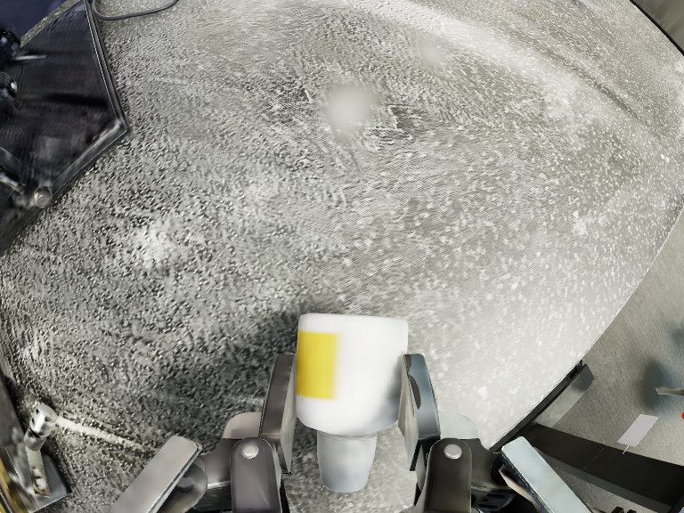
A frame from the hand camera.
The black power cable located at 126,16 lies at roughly 8.8 inches from the camera.
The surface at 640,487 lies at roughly 13.8 inches from the camera.
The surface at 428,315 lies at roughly 6.7 inches from the camera.
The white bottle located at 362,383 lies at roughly 4.5 inches from the camera.
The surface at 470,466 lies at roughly 3.0 inches from the camera.
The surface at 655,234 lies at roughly 7.2 inches from the camera.
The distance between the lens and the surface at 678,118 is 8.4 inches.
